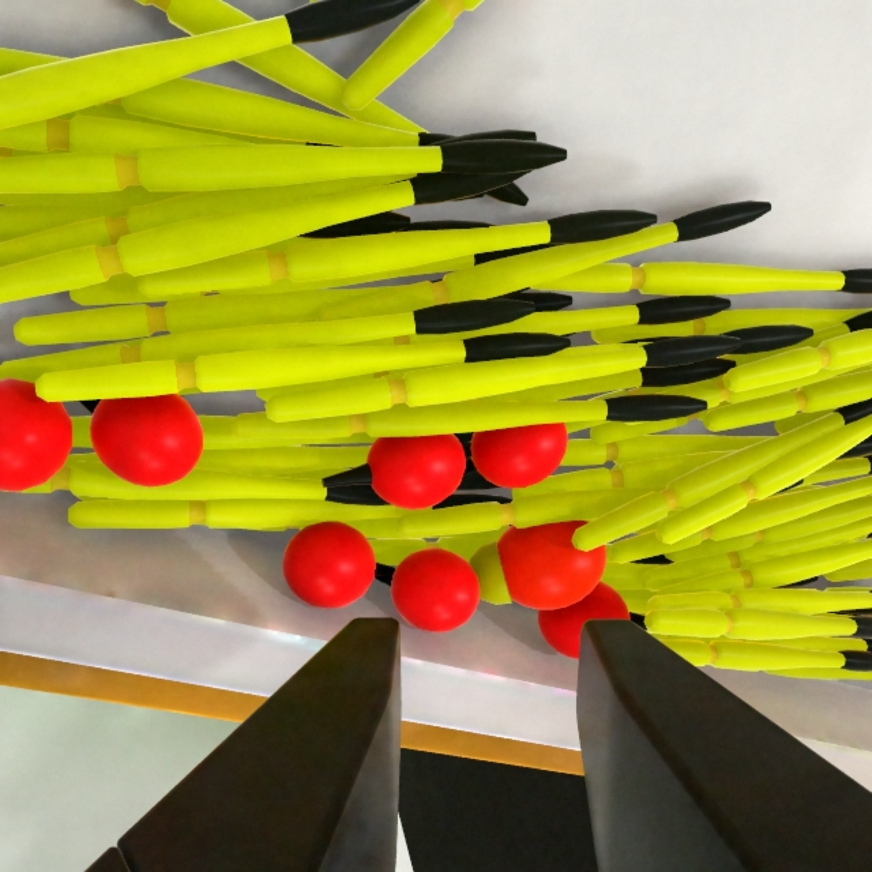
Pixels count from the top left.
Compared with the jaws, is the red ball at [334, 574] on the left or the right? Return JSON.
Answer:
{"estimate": "left"}
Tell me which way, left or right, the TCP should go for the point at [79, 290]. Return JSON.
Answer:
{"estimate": "left"}
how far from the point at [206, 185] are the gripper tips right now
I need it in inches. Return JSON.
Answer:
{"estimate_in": 2.1}
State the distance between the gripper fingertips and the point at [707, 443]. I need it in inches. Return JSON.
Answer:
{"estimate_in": 2.5}
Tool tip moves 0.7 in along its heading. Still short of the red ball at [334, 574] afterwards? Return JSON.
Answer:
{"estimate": true}
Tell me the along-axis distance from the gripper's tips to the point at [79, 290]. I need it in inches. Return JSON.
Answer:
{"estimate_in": 1.1}
